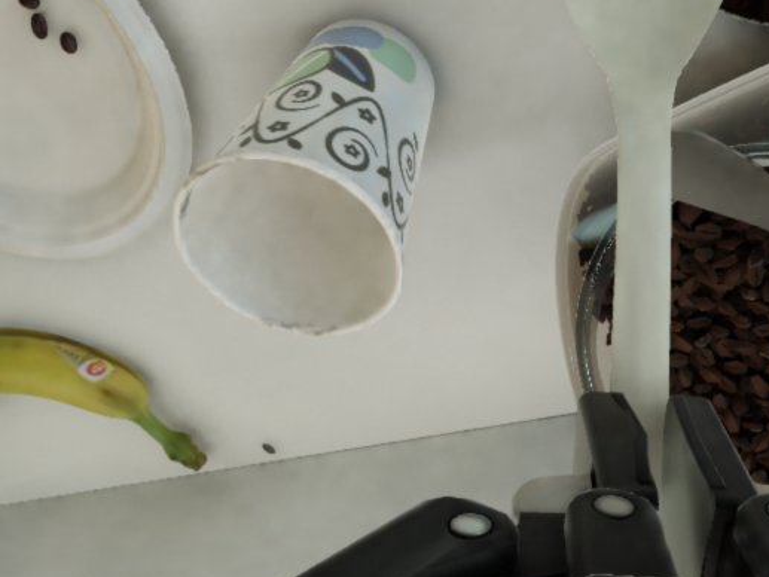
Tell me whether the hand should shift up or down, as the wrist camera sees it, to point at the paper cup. Up
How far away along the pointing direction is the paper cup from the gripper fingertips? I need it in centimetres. Approximately 18.8 cm
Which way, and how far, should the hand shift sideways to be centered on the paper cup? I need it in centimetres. 8.1 cm to the left
